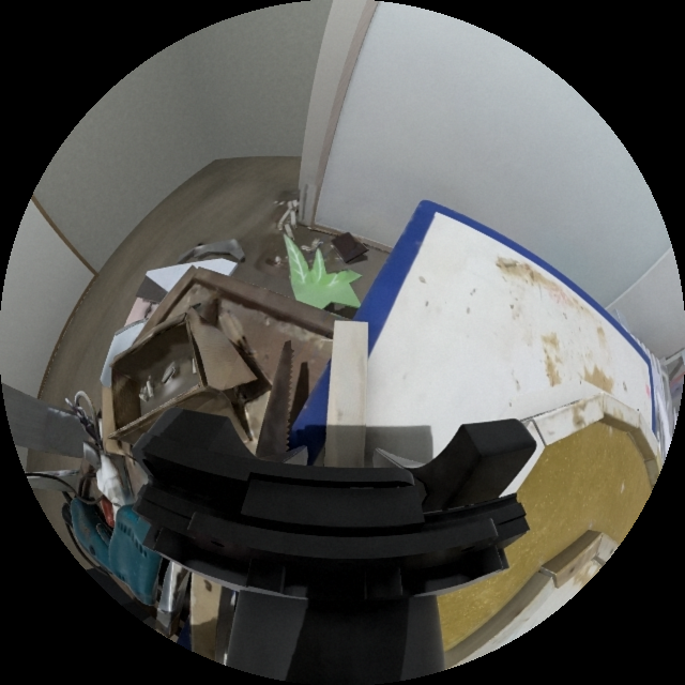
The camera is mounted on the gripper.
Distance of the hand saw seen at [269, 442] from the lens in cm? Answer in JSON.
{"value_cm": 16.1}
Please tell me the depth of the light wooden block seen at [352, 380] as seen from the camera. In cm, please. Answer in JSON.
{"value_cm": 16.5}
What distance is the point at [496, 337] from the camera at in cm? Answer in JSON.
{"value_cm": 20.7}
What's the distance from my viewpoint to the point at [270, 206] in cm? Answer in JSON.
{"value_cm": 131.0}
